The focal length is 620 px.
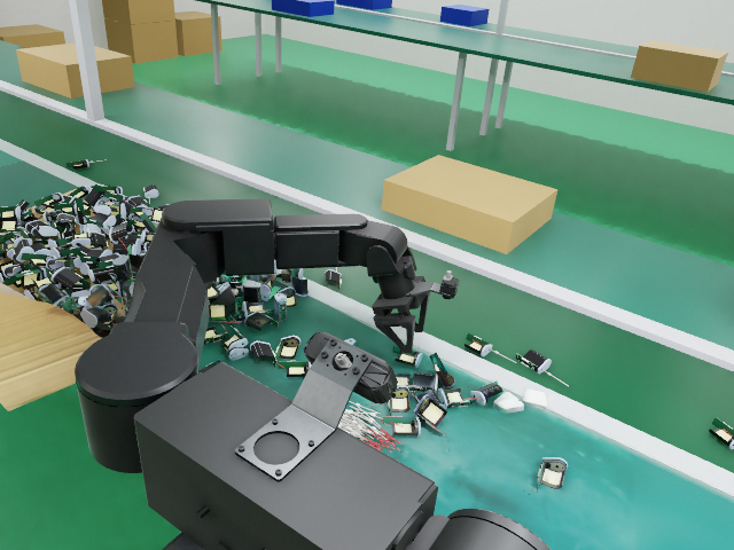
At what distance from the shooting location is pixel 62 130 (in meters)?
2.086

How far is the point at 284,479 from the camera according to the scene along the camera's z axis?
0.518 m

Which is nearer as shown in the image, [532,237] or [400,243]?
[400,243]

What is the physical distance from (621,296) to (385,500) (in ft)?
3.316

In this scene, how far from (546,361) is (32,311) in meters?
0.862

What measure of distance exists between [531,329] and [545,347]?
61 millimetres

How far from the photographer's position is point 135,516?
165.2cm

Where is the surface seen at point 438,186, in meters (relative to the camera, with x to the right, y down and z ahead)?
(0.185, -0.229, 1.610)

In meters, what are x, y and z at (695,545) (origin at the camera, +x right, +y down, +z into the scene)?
(0.426, 0.352, 0.809)

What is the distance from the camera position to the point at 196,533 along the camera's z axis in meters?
0.582

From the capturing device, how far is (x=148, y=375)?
2.042ft

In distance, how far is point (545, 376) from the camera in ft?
3.667

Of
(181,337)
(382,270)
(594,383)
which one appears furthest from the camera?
(594,383)

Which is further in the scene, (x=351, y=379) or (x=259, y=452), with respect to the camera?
(x=351, y=379)

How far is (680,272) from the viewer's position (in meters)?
1.469

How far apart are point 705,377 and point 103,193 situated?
1368 mm

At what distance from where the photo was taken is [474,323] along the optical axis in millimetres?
1249

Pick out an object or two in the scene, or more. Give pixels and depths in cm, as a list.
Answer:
- electronic component (724,432): 101.6 cm
- grey rail (576,408): 102.6 cm
